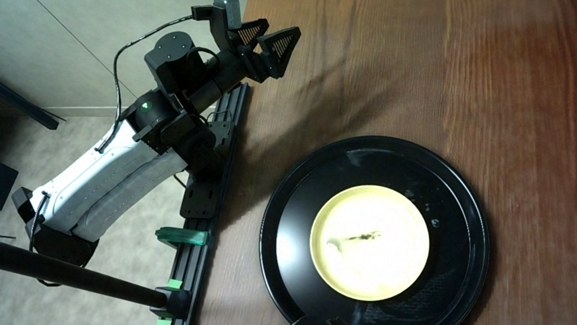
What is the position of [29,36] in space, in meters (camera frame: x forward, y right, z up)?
(1.528, -0.942, 0.455)

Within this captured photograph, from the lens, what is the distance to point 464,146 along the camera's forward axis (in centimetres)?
71.9

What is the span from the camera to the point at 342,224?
707 mm

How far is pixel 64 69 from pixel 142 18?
0.570 meters

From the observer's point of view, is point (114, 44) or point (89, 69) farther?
point (89, 69)

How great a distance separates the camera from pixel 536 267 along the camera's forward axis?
2.010 feet

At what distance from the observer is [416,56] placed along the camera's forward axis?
2.703 feet

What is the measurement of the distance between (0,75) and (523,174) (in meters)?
2.034

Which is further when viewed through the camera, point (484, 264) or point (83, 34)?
point (83, 34)

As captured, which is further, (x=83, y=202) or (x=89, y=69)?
(x=89, y=69)

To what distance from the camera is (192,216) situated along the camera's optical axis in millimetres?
759

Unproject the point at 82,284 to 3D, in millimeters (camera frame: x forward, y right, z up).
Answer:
(510, -250, -148)

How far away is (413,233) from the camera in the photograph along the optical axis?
67.1cm

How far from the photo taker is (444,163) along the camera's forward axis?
2.263 feet

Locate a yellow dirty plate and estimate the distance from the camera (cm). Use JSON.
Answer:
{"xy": [376, 246], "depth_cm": 67.7}

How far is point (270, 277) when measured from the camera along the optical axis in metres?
0.687

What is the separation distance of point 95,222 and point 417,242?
50.6 cm

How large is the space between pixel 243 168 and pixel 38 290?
4.492 ft
